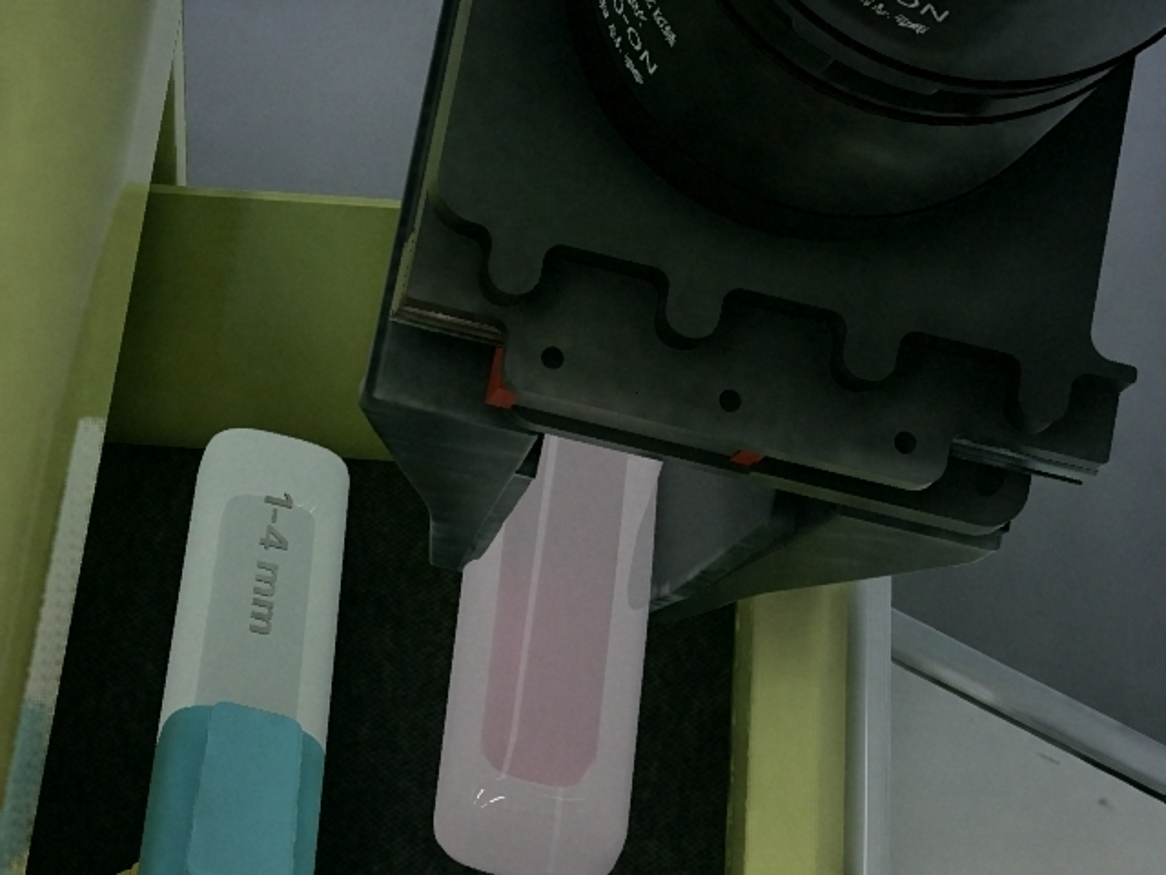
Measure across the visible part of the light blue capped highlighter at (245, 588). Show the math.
True span ≈ 2.3 cm
Edges: (180, 582), (338, 597)
Span in the image = √((338 − 180)² + (597 − 582)²) = 159 px
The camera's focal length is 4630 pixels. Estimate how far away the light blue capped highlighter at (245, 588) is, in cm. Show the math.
Distance from the camera = focal length × true span / span in the image = 4630 × 2.3 / 159 = 67.0 cm
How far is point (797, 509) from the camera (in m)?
0.534
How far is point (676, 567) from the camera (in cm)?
57.0
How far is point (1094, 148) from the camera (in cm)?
51.1
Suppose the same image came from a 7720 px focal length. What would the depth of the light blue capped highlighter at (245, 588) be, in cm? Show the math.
Distance from the camera = focal length × true span / span in the image = 7720 × 2.3 / 159 = 111.7 cm
